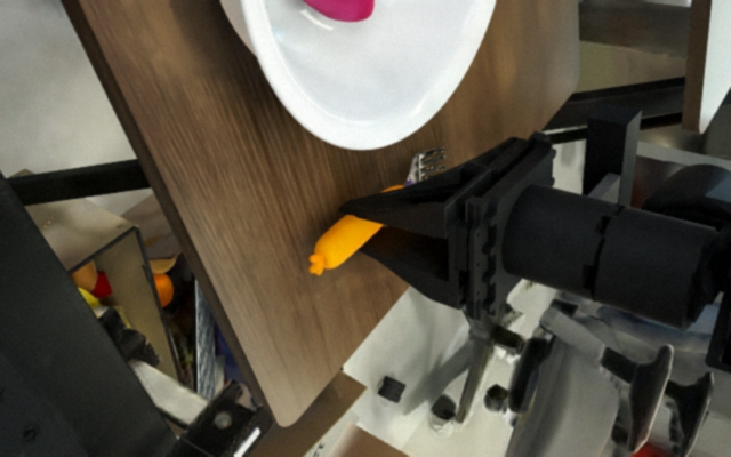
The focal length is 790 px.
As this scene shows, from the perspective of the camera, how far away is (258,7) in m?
0.304

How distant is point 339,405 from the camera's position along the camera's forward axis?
1.399 m

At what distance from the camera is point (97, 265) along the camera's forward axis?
3.443ft

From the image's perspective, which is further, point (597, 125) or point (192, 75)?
point (597, 125)

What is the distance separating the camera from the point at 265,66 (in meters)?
0.316

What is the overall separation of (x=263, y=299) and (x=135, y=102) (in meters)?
0.156

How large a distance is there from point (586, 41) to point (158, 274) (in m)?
1.385

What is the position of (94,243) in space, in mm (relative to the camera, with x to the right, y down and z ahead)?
(-315, 18, 915)

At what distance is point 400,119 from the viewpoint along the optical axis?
0.406 m

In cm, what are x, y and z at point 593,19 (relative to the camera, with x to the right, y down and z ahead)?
(63.2, -57.8, 218.5)

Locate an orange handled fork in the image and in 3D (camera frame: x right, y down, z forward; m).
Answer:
[362,231], at (-0.002, 0.002, 0.480)

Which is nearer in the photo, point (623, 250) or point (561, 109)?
point (623, 250)

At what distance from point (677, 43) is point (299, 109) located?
1.887m

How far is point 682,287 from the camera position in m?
0.397

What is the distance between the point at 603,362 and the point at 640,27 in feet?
3.128

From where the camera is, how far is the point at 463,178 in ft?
1.611

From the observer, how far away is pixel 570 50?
0.720 meters

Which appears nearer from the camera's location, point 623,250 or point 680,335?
point 623,250
